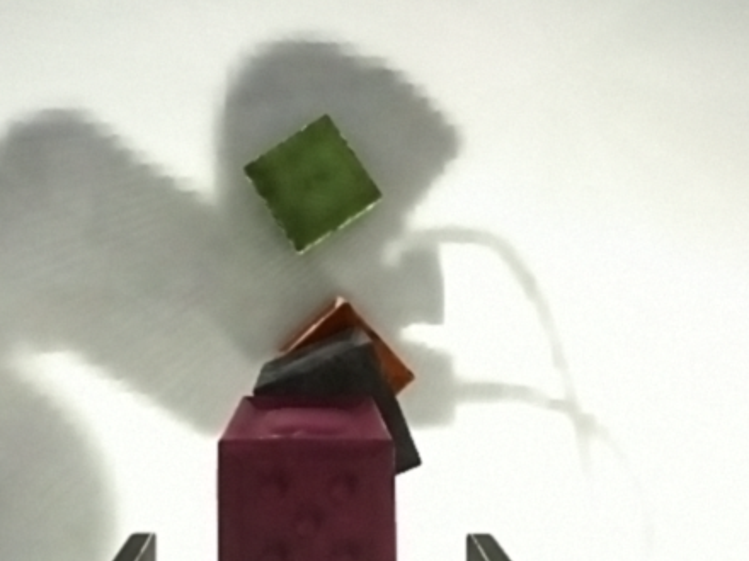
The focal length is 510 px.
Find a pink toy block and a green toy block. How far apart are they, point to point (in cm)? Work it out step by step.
Pink toy block: pixel (291, 560), depth ~ 15.7 cm
Green toy block: pixel (322, 182), depth ~ 26.9 cm
Offset across the image ~ 13.2 cm
Depth offset = 26.9 - 15.7 = 11.2 cm
Total distance = sqrt(offset across the image**2 + depth offset**2) = sqrt(13.2**2 + 11.2**2) = 17.3 cm
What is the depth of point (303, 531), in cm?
15.5
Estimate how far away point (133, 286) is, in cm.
31.7
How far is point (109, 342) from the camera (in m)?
0.32
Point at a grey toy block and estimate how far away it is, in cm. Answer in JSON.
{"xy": [334, 368], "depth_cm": 20.9}
